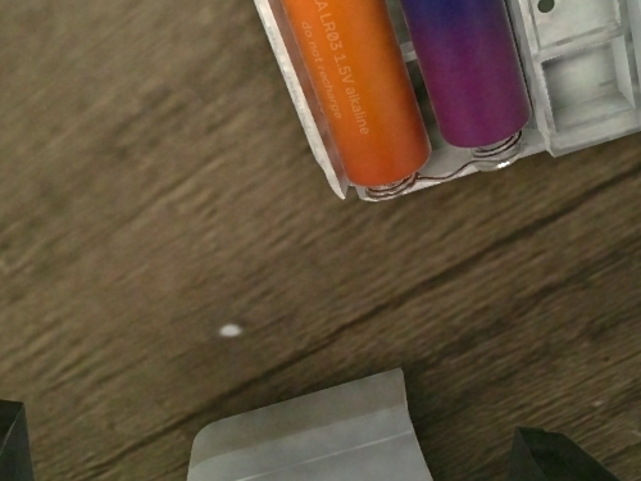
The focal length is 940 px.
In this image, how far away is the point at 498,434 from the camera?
0.14 metres

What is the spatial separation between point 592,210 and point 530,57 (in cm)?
3.4

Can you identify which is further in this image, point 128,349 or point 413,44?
point 128,349

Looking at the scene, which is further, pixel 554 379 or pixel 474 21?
pixel 554 379

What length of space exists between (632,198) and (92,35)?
0.07m

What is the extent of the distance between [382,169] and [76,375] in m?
0.06

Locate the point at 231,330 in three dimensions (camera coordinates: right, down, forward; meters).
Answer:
(-0.013, 0.013, 0.134)

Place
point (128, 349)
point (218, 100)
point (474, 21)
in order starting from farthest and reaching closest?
point (128, 349) > point (218, 100) > point (474, 21)

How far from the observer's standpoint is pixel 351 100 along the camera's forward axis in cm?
9.8

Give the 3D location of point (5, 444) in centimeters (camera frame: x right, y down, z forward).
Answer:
(-3.0, 1.9, 8.9)

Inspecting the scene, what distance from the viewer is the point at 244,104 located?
0.12 meters

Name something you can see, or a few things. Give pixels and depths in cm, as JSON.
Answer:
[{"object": "orange battery", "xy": [376, 87], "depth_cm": 9.8}, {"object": "blue-purple battery", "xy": [441, 32], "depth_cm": 9.5}]

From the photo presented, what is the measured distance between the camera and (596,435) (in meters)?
0.14

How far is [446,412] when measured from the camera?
0.14m

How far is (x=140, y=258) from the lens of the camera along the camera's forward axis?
0.420ft

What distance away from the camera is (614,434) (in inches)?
5.69

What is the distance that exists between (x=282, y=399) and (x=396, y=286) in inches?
1.03

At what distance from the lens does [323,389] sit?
140 mm
